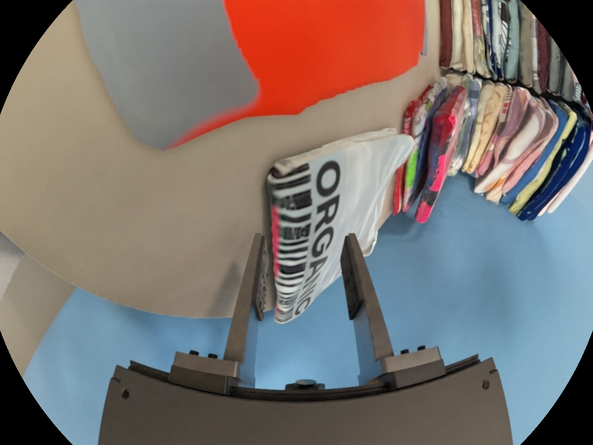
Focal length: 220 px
1. Tell me if the folded red shirt seen at x=451, y=121 is nearer to the camera than 0.45m. Answer in JSON.
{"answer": true}
2. Straight-line distance, the folded red shirt seen at x=451, y=121 to the folded white shirt seen at x=363, y=169? (Unit: metres) Answer in JSON.
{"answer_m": 0.187}
3. How far off is pixel x=387, y=45 from pixel x=186, y=306? (Unit: metres) Answer in JSON.
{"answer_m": 0.311}
4. Depth reading at the folded white shirt seen at x=363, y=169? (Unit: metres) Answer in JSON.
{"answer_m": 0.210}
